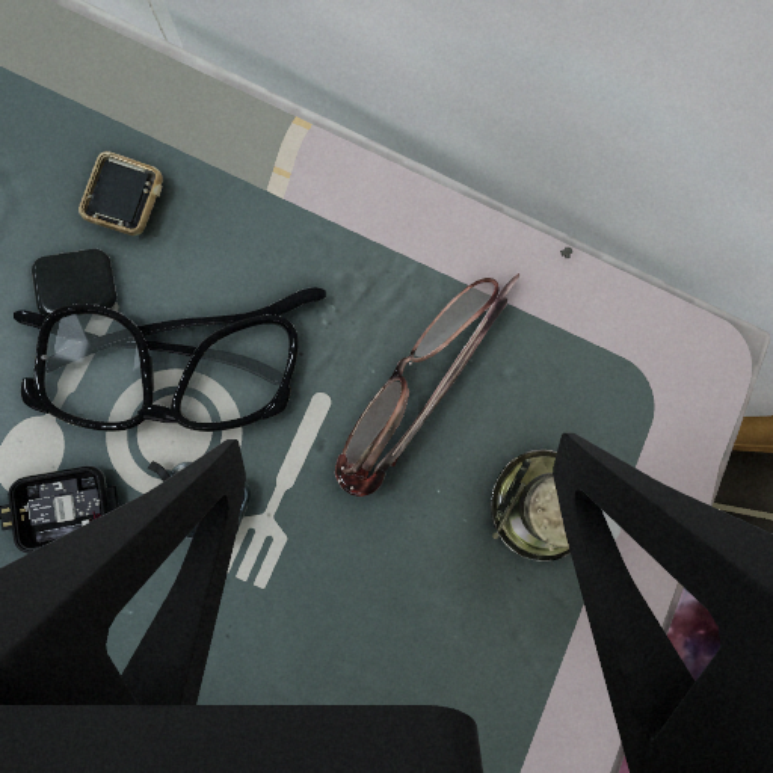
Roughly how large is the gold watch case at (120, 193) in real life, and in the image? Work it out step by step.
True span ≈ 4.1 cm
Edges: (109, 227), (133, 160)
Span in pixels = √((133 - 109)² + (227 - 160)²) = 71 px
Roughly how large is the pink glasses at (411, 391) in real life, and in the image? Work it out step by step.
True span ≈ 14.9 cm
Edges: (343, 489), (493, 277)
Span in pixels = √((493 - 343)² + (489 - 277)²) = 260 px
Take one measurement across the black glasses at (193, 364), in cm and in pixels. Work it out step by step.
True span ≈ 13.8 cm
Edges: (33, 376), (297, 357)
Span in pixels = √((297 - 33)² + (376 - 357)²) = 265 px
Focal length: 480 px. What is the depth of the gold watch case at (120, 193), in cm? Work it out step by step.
Distance = focal length · true span / span in pixels = 480 · 4.1 / 71 = 27.7 cm
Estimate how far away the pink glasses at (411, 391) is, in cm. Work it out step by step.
Distance = focal length · true span / span in pixels = 480 · 14.9 / 260 = 27.5 cm
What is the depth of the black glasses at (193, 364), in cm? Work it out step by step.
Distance = focal length · true span / span in pixels = 480 · 13.8 / 265 = 25.0 cm
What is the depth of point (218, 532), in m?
0.115
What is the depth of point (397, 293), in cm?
29.0
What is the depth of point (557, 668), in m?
0.281
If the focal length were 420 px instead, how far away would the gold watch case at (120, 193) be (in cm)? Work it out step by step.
Distance = focal length · true span / span in pixels = 420 · 4.1 / 71 = 24.3 cm
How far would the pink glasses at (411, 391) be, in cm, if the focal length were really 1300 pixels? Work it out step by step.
Distance = focal length · true span / span in pixels = 1300 · 14.9 / 260 = 74.5 cm
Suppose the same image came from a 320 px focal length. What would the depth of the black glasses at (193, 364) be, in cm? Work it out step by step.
Distance = focal length · true span / span in pixels = 320 · 13.8 / 265 = 16.7 cm
